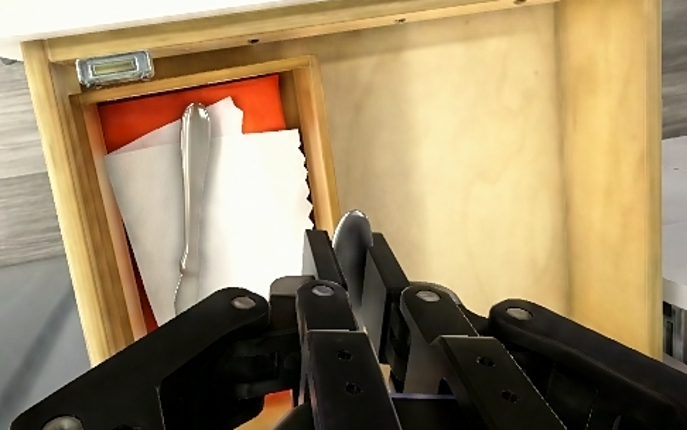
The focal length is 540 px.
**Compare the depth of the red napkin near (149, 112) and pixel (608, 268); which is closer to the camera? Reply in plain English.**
The closer one is the red napkin near (149, 112).

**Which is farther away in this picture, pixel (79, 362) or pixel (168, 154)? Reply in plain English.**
I'd go with pixel (79, 362).

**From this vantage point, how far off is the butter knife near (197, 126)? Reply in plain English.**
350 mm, roughly.

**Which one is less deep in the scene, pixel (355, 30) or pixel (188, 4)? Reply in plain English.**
Pixel (188, 4), by the look of it.

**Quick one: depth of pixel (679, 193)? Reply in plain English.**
The camera is 858 mm from pixel (679, 193).

